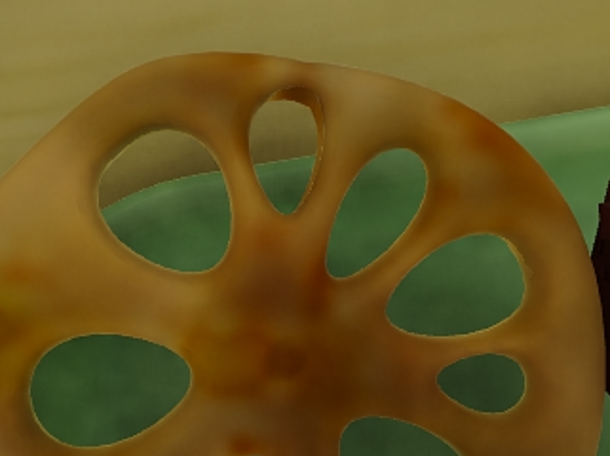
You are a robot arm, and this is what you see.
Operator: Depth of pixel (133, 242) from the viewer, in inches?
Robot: 4.2
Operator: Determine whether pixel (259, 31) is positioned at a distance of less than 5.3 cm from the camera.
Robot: no
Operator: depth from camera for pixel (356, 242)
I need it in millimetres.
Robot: 116
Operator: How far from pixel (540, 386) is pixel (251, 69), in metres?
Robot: 0.034
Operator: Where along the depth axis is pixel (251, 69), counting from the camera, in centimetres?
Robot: 6.6
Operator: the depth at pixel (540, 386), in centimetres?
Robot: 6.9
